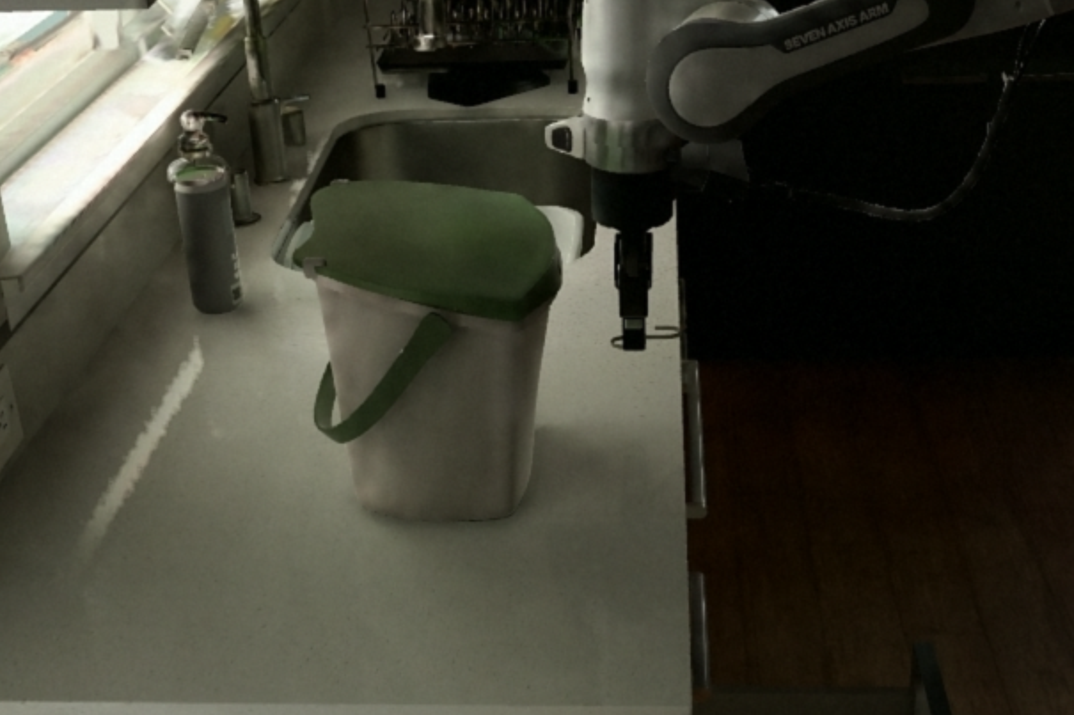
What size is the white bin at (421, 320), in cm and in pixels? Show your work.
True span ~ 30.5 cm
Endpoints: (396, 517), (438, 184)
Span in pixels = sqrt((438 - 396)**2 + (517 - 184)**2) = 336 px
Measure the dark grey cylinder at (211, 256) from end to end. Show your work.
True span ~ 16.2 cm
Endpoints: (198, 167), (220, 313)
Span in pixels = sqrt((220 - 198)**2 + (313 - 167)**2) = 148 px
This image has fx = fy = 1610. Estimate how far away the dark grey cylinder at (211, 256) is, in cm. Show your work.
Distance = focal length * true span / span in pixels = 1610 * 16.2 / 148 = 176.2 cm
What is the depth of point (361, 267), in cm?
126.4
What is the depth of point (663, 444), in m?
1.476
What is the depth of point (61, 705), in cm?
116.9
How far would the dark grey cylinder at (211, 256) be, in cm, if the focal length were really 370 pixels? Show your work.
Distance = focal length * true span / span in pixels = 370 * 16.2 / 148 = 40.5 cm
